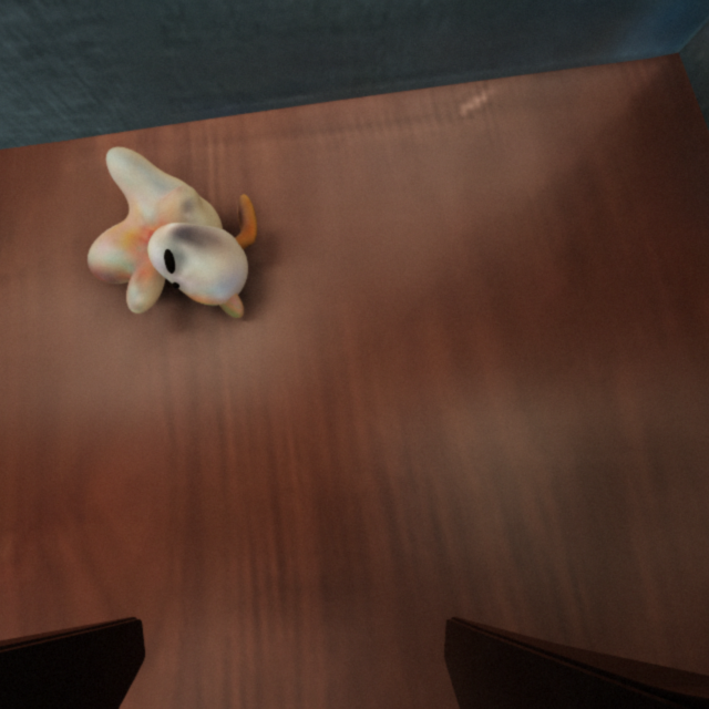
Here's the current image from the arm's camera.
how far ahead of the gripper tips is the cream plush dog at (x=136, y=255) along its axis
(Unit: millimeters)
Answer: 64mm.
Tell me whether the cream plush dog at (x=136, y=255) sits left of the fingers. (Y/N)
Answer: Y.
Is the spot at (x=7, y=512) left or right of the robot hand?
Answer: Left.
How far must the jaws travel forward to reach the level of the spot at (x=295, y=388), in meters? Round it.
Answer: 0.07m.
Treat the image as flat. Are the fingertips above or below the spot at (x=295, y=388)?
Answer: Below.
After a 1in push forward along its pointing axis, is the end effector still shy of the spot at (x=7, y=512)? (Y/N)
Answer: Y.
